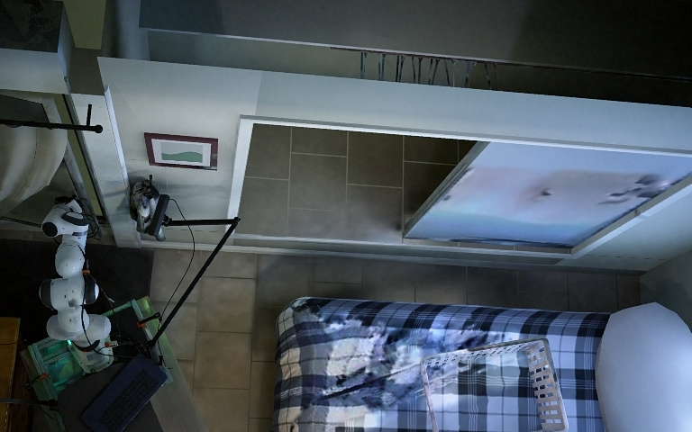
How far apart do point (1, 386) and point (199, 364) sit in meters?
1.211

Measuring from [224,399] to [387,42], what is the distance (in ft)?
7.226

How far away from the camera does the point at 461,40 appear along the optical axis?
3942 millimetres

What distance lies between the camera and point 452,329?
4639 mm

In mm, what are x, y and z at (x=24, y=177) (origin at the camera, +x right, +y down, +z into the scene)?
(-1245, -148, 3724)

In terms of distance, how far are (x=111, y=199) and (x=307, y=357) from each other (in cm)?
116.4

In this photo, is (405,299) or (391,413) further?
(405,299)

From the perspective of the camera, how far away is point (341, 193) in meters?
5.077

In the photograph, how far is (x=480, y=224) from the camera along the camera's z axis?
475.7cm

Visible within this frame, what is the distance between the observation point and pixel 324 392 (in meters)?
4.453

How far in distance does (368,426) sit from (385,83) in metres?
1.951

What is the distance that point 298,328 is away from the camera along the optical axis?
4582 mm

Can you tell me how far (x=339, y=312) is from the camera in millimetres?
4621

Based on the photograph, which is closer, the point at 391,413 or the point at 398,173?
the point at 391,413

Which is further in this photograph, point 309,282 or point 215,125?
point 309,282

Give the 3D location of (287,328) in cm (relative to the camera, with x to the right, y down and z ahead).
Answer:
(-28.0, 54.1, 463.2)

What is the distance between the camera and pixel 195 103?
10.730 feet
